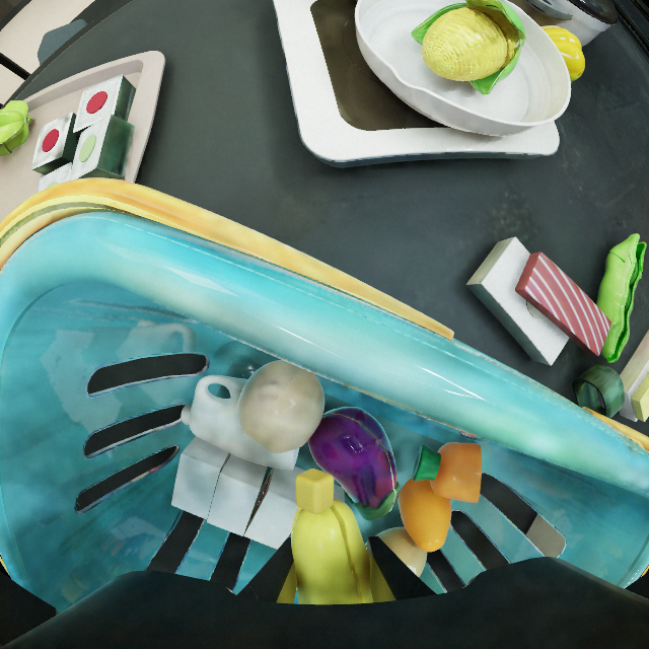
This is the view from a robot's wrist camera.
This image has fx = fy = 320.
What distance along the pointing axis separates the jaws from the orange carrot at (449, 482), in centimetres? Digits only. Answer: 4
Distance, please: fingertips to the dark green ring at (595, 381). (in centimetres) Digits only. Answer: 19
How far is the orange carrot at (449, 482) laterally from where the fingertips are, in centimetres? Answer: right 6
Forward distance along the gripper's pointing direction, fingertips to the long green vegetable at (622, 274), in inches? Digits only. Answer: 2
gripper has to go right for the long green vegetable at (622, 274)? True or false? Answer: True
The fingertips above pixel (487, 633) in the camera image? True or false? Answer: True
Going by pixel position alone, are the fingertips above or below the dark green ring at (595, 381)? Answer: Below
